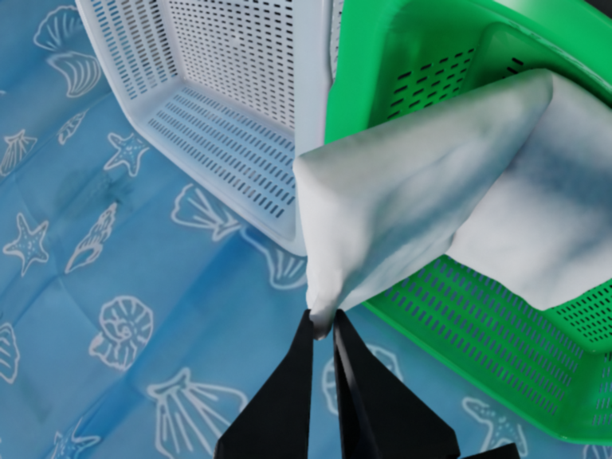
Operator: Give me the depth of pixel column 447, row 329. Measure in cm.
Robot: In camera coordinates, pixel column 447, row 329 has a depth of 24.5 cm.
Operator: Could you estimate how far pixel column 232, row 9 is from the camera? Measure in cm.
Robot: Measured from the camera, pixel column 232, row 9 is 22.2 cm away.
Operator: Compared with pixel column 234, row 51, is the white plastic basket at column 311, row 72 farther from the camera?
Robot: no
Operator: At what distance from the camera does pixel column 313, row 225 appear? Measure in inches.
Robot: From the viewpoint of this photo, pixel column 313, row 225 is 3.7 in away.
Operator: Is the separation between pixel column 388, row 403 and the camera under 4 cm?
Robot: no
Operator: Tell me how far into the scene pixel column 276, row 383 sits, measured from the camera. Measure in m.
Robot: The camera is separated from pixel column 276, row 383 by 0.073 m.
